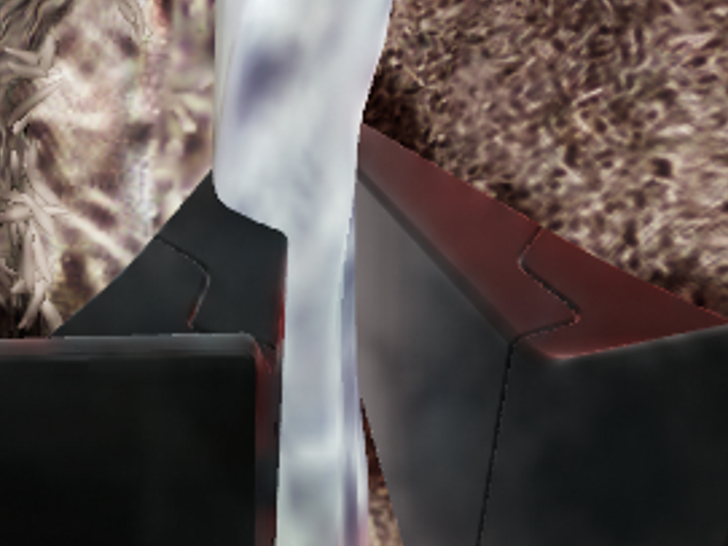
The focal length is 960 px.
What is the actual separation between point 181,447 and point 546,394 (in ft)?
0.09

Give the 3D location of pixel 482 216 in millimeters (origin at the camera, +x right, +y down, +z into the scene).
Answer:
(9, -5, 81)

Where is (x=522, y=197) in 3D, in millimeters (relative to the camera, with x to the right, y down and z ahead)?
(68, -35, 437)

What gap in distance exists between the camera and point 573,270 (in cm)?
7.2

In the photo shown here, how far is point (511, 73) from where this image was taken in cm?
42.3

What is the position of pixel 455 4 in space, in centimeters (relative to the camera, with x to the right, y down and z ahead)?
(3.9, -11.6, 41.1)

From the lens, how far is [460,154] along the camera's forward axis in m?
0.43

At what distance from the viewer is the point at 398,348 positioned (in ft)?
0.28

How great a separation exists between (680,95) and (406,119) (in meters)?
0.11

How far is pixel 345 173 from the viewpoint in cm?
7.7

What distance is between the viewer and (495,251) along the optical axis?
0.243 feet

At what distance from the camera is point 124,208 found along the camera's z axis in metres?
0.13

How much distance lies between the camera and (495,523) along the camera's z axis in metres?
0.07

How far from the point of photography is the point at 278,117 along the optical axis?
0.251ft
